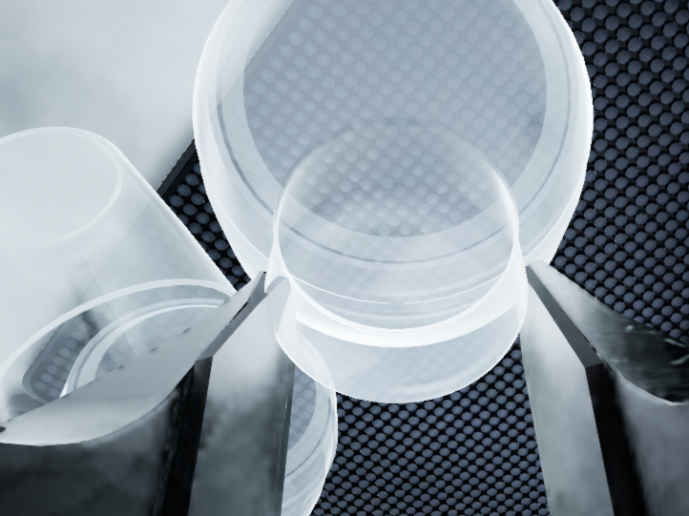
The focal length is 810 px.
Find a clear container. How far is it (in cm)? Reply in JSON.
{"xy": [409, 45], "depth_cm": 14.4}
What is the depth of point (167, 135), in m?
0.332
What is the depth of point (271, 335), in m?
0.130
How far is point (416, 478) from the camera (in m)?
0.423
